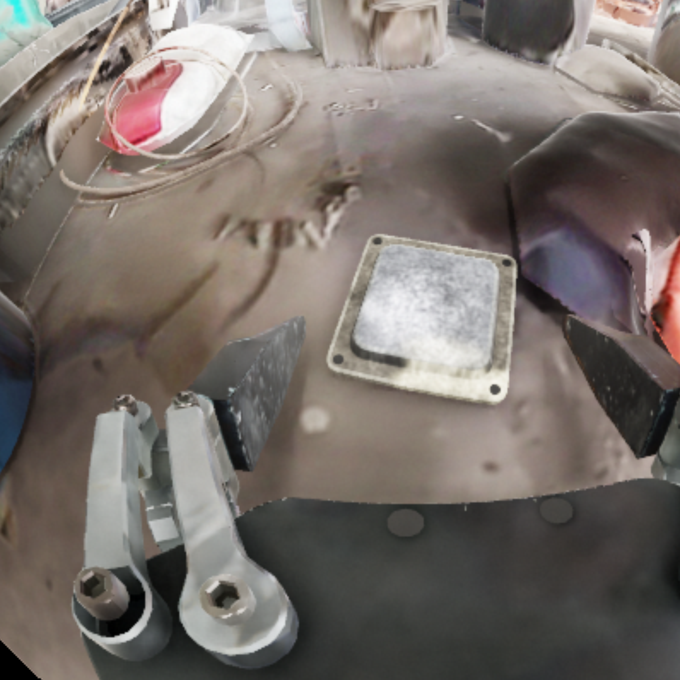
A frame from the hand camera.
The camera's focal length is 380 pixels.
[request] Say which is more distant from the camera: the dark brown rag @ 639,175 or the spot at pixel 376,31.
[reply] The spot at pixel 376,31
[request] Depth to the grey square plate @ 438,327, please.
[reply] ~132 mm
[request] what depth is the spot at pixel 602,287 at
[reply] ~114 mm
